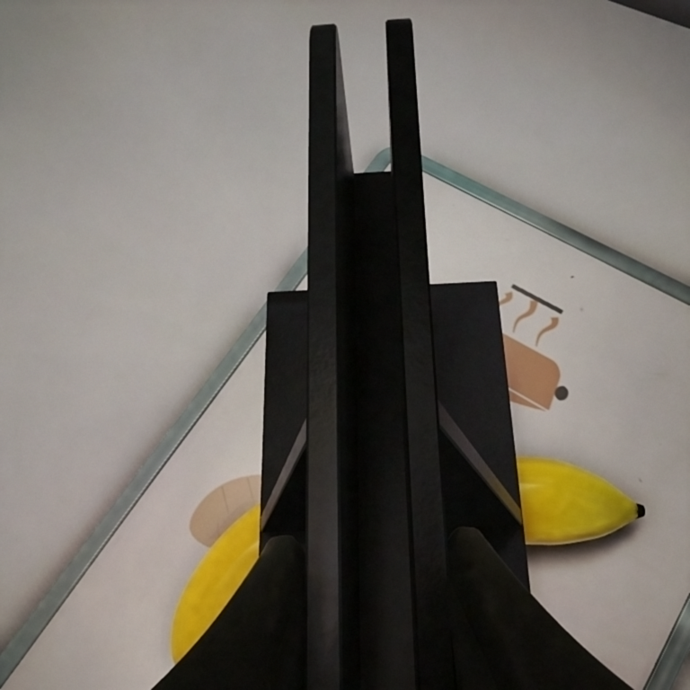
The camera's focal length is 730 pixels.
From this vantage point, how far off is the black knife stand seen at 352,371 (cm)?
The camera is 14 centimetres from the black knife stand seen at 352,371.

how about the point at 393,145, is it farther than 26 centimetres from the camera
no

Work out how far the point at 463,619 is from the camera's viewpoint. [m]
The camera is 0.09 metres from the point at 463,619.

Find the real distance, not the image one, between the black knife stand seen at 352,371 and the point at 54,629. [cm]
Somewhere around 22 centimetres.

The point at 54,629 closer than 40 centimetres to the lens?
yes

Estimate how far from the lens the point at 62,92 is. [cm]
Approximately 41 centimetres.

